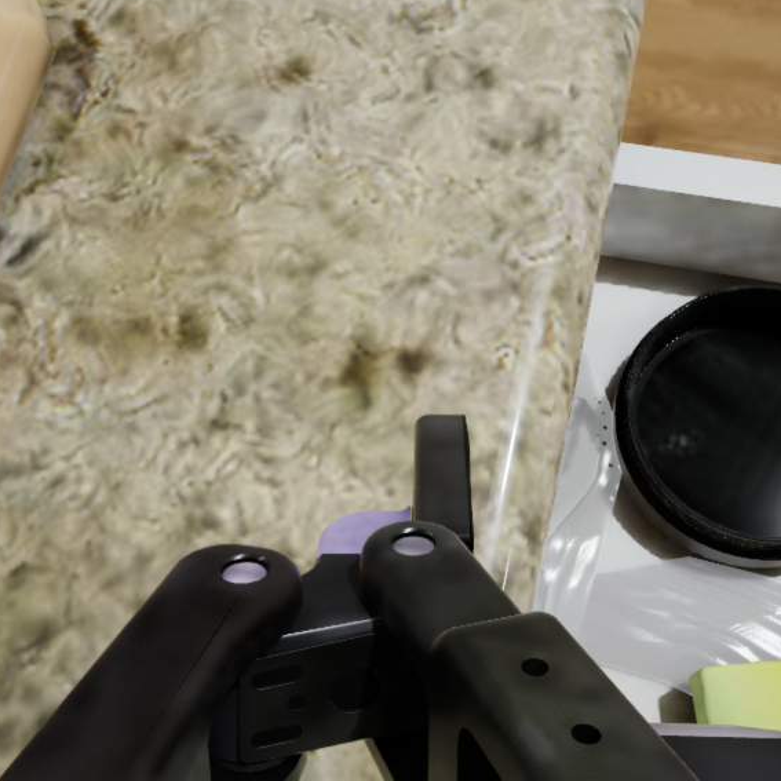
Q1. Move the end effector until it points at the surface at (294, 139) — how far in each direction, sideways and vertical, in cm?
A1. 7.1 cm left; 2.7 cm up

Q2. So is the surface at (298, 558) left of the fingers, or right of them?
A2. Left

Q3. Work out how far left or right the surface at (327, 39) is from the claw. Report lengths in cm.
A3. 6.4 cm left

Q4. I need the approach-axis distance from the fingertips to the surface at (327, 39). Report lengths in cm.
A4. 16.7 cm

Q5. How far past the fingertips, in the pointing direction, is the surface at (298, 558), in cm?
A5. 6.7 cm

